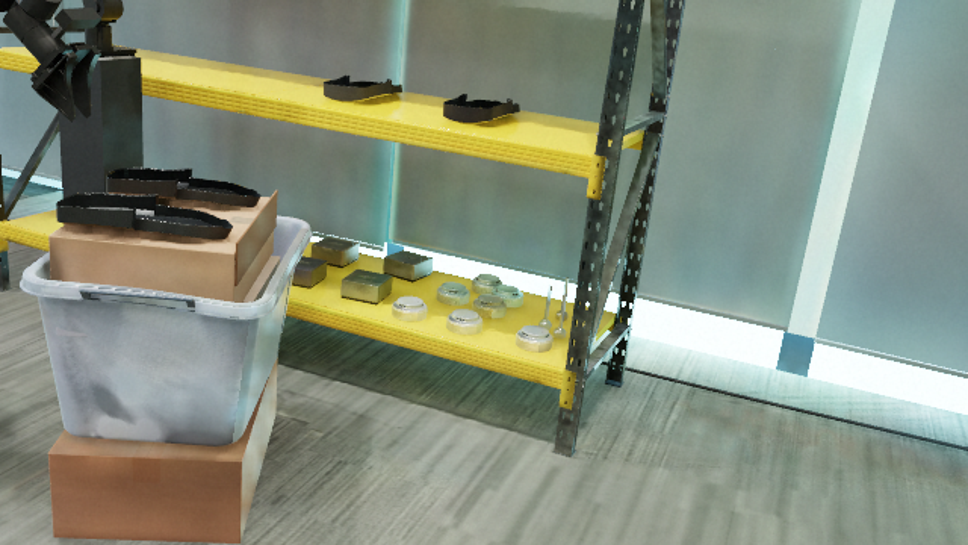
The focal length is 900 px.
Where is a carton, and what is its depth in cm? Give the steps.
Pixel: (218, 482)
Endpoints: (48, 451), (265, 451)
Span in the image = 265 - 48 = 217 px
Real span ≈ 46.0 cm
Distance from the camera = focal length * real span / span in the image = 900 * 46.0 / 217 = 190.8 cm
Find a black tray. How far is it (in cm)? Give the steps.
Pixel: (105, 215)
Endpoints: (56, 203), (229, 221)
Span in the image = sqrt((229 - 56)^2 + (221 - 203)^2) = 174 px
Real span ≈ 31.9 cm
Distance from the camera = focal length * real span / span in the image = 900 * 31.9 / 174 = 165.0 cm
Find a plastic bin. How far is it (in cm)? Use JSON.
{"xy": [223, 350], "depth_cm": 168.0}
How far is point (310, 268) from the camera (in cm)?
256.3
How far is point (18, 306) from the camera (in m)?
2.808
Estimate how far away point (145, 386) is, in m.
1.720
